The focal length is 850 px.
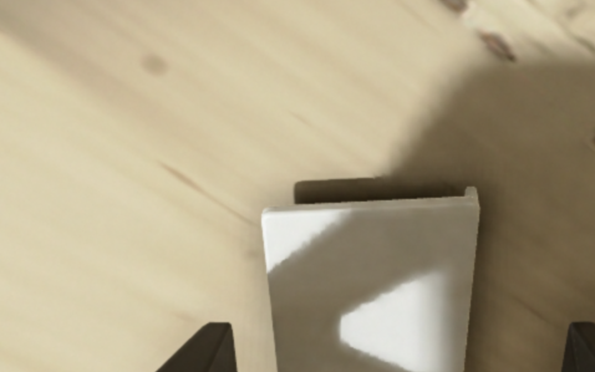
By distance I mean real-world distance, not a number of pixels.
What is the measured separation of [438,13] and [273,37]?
17mm

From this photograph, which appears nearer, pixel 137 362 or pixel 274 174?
pixel 274 174

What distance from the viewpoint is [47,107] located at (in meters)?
0.097

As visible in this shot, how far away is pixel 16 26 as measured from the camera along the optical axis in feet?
0.298

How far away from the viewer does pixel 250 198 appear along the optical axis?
4.08 inches

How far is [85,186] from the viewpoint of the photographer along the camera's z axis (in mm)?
104

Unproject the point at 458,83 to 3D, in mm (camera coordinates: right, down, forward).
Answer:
(18, -11, 92)

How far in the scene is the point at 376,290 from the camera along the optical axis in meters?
0.103

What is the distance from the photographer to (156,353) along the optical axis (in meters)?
0.123

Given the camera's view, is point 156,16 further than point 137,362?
No

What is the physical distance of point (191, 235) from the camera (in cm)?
10.8

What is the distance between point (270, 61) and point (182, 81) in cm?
1.0

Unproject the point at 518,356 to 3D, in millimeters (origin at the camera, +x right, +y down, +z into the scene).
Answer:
(32, 24, 120)

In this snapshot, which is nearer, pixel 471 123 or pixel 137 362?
pixel 471 123

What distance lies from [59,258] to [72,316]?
1.1 cm

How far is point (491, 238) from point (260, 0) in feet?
0.138

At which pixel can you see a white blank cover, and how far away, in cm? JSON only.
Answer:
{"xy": [332, 280], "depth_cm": 10.2}

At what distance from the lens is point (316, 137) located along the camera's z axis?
97 mm
